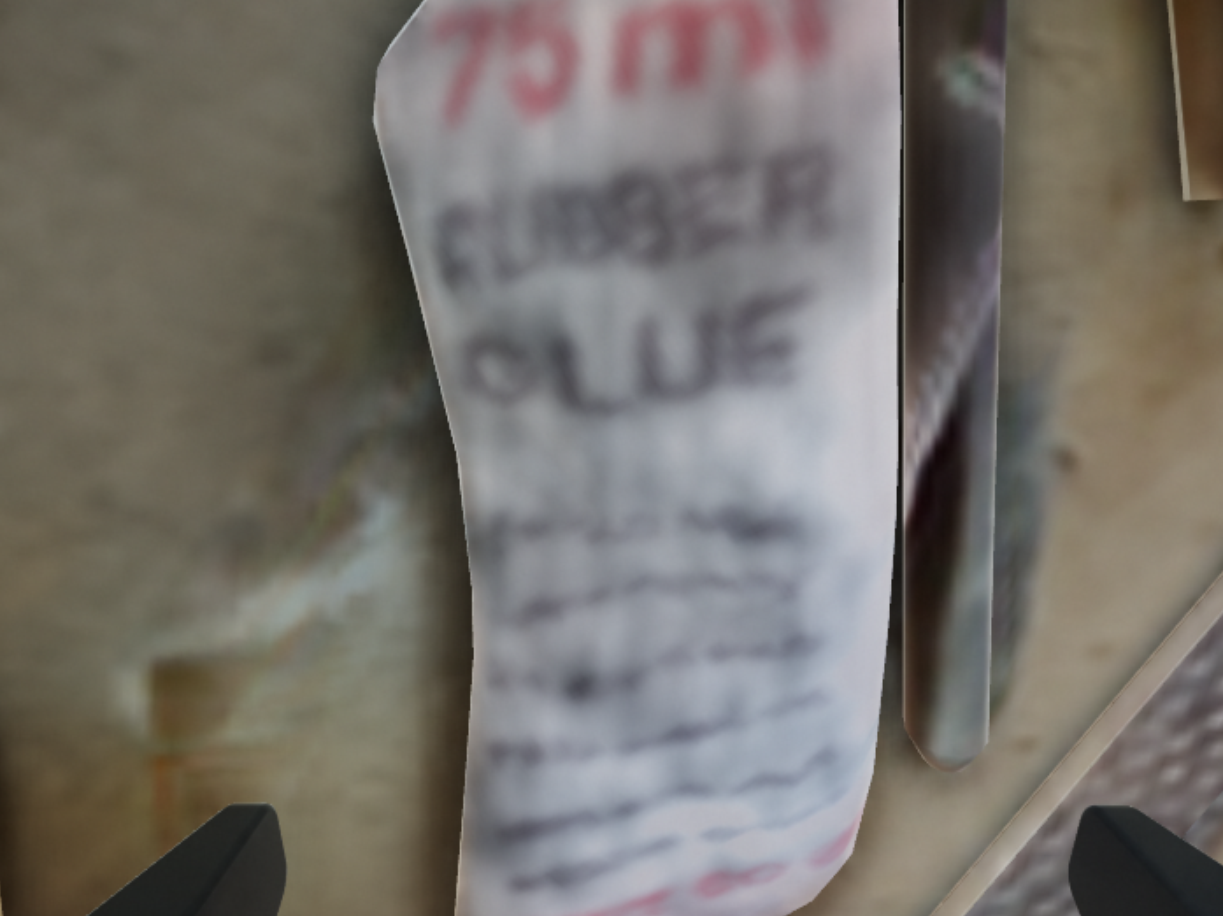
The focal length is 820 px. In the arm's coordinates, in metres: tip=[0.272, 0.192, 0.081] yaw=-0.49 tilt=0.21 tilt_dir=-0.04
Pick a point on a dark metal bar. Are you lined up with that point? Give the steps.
Dark metal bar: pixel (955, 674)
Where the gripper would land: (652, 774)
Gap right in the image: about 0.045 m
Gap up in the image: about 0.001 m
Image right, in the arm's axes = (cos(yaw), sin(yaw)) = (cos(-0.49), sin(-0.49)) = (0.882, -0.471)
Image up, in the arm's axes = (-sin(yaw), cos(yaw)) = (0.471, 0.882)
Move = gap right * image right + gap up * image up = 0.045 * (0.882, -0.471) + 0.001 * (0.471, 0.882) = (0.040, -0.020) m
Goal = tip + move = (0.272, 0.192) + (0.040, -0.020) = (0.312, 0.172) m
Distance to move = sqrt(0.040^2 + (-0.020)^2) = 0.045 m
Lined up (within 0.02 m)? 0.045 >= 0.02, so no
